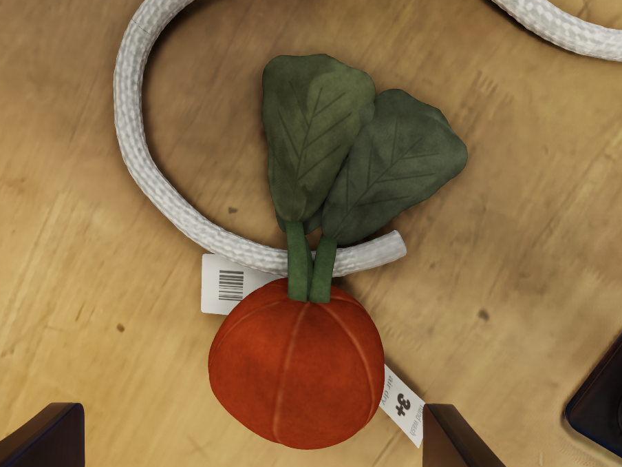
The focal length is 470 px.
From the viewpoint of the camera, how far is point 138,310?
10.02 inches

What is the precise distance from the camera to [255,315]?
19.8 centimetres

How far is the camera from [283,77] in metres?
0.221

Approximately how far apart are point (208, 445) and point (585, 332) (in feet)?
0.716

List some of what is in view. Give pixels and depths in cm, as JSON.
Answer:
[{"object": "radish plush", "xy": [293, 376], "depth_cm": 18.3}, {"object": "white rope", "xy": [252, 255], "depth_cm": 23.2}]

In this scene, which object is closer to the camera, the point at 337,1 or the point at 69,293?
the point at 337,1

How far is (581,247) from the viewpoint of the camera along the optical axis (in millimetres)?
243

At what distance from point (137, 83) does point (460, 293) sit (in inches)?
7.64

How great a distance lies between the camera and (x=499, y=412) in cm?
26.2

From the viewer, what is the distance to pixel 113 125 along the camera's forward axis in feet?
0.770

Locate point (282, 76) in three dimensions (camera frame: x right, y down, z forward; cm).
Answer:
(-1.4, -7.4, 22.1)

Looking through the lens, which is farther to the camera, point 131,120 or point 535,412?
point 535,412

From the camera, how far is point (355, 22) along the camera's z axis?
0.223 metres

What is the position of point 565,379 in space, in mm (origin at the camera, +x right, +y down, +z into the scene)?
(138, 79, 257)

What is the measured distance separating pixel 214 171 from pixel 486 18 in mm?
150

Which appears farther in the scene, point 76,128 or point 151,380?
point 151,380

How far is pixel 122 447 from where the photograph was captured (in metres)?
0.272

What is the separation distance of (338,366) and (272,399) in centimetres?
2.9
